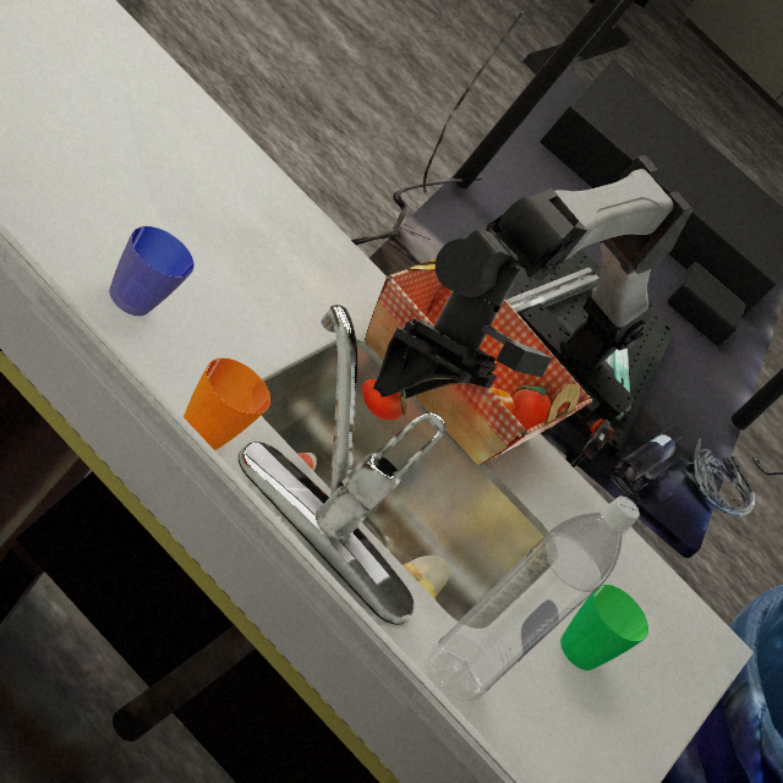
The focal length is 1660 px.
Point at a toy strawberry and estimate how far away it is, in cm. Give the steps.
Pixel: (394, 404)
Edge pixels: (362, 392), (405, 409)
Span in pixels = √((405 − 362)² + (409 − 392)²) = 46 px
Physical span ≈ 5.3 cm
Distance from the camera = focal length × physical span ÷ span in pixels = 1660 × 5.3 ÷ 46 = 191.3 cm
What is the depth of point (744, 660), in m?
2.08
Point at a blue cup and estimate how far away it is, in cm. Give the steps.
Pixel: (160, 266)
Edge pixels: (113, 300), (176, 238)
Span in pixels = √((176 − 113)² + (300 − 238)²) = 88 px
Physical span ≈ 9.8 cm
Distance from the camera = focal length × physical span ÷ span in pixels = 1660 × 9.8 ÷ 88 = 184.9 cm
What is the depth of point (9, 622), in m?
2.61
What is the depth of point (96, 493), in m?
2.16
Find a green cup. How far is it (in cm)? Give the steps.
Pixel: (613, 611)
Edge pixels: (572, 663), (634, 600)
Span in pixels = √((634 − 572)² + (663 − 600)²) = 88 px
Physical span ≈ 10.1 cm
Distance from the camera = focal length × physical span ÷ span in pixels = 1660 × 10.1 ÷ 88 = 190.5 cm
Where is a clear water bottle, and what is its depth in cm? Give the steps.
Pixel: (456, 662)
Edge pixels: (502, 578), (552, 629)
Span in pixels = √((552 − 502)² + (629 − 578)²) = 71 px
Physical span ≈ 7.1 cm
Distance from the camera = focal length × physical span ÷ span in pixels = 1660 × 7.1 ÷ 71 = 166.0 cm
